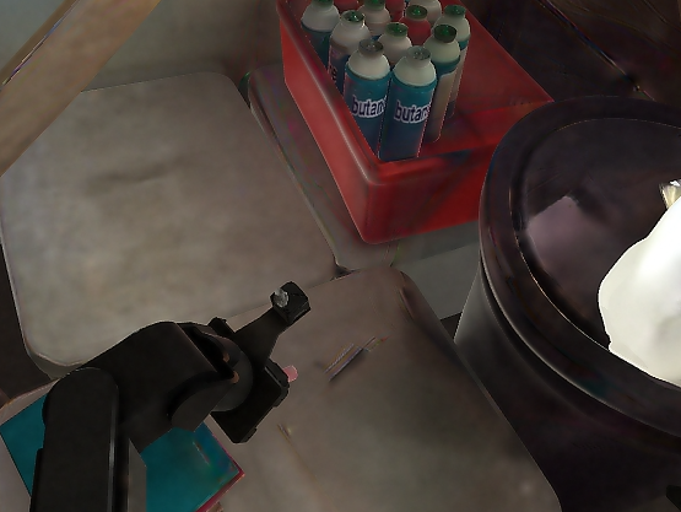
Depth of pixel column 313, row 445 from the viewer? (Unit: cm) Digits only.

64.7

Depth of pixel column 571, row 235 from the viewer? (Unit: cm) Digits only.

61.7

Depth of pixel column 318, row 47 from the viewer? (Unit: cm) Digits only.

90.8

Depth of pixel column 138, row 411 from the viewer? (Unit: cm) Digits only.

40.1

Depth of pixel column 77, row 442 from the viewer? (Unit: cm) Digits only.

37.4

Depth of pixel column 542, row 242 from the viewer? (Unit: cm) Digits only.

60.7

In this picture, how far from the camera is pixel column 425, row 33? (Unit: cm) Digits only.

88.3

